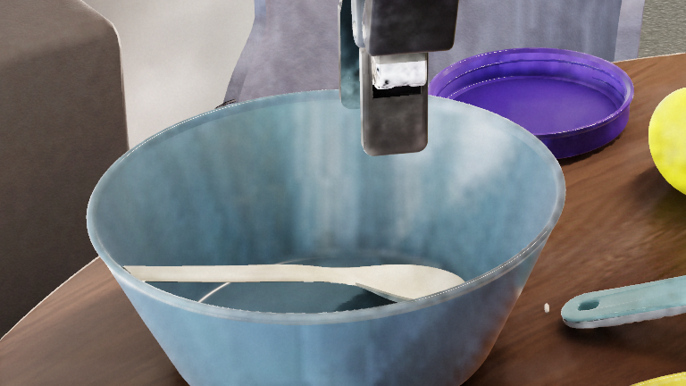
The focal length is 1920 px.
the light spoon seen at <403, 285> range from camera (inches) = 29.5
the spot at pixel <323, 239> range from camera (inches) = 30.6
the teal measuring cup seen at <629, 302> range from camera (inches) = 28.1
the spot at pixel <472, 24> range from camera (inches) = 93.6
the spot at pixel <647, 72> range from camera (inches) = 36.4
